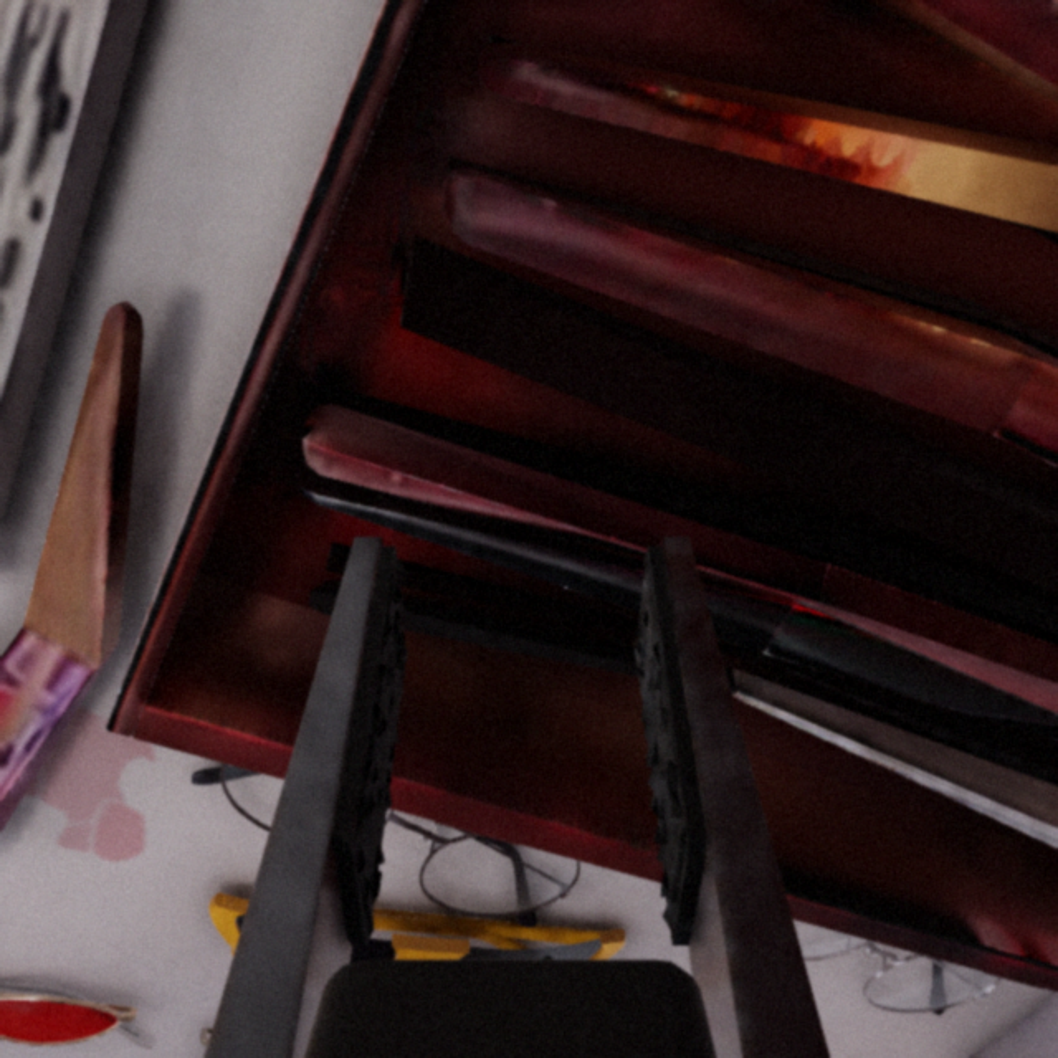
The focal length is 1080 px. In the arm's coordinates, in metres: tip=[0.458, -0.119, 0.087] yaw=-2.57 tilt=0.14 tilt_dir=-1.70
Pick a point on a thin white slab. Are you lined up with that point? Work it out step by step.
Thin white slab: pixel (933, 771)
Spot straight below the gripper: (484, 350)
Error right in the picture ≈ 0.131 m
Error up in the picture ≈ -0.134 m
Picture right, in the arm's axes = (cos(yaw), sin(yaw)) = (cos(-2.57), sin(-2.57)) = (-0.841, -0.541)
Picture up, in the arm's axes = (-sin(yaw), cos(yaw)) = (0.541, -0.841)
Move = error right × picture right + error up × picture up = 0.131 × (-0.841, -0.541) + (-0.134) × (0.541, -0.841) = (-0.183, 0.042) m
New position = tip + move = (0.458, -0.119) + (-0.183, 0.042) = (0.275, -0.077) m
Length of the move = √((-0.183)² + 0.042²) = 0.188 m
Lined up (within 0.02 m)? 0.188 ≥ 0.02, so no
